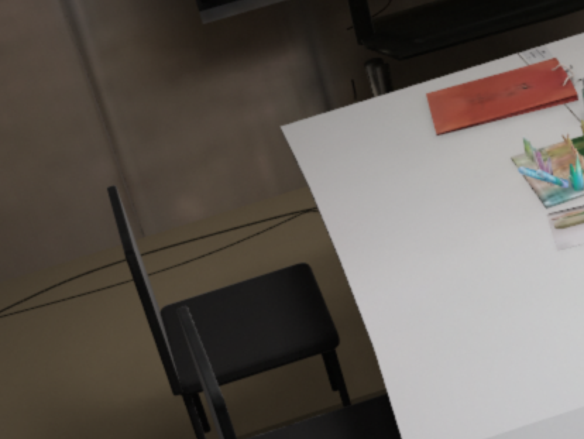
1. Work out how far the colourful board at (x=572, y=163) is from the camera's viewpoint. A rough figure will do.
about 4.1 m
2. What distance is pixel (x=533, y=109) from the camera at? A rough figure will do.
about 4.4 m
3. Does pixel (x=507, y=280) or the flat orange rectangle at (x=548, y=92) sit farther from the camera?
the flat orange rectangle at (x=548, y=92)
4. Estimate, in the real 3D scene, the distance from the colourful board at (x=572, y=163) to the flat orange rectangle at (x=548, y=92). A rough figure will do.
about 0.4 m
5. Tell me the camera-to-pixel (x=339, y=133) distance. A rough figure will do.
about 4.6 m
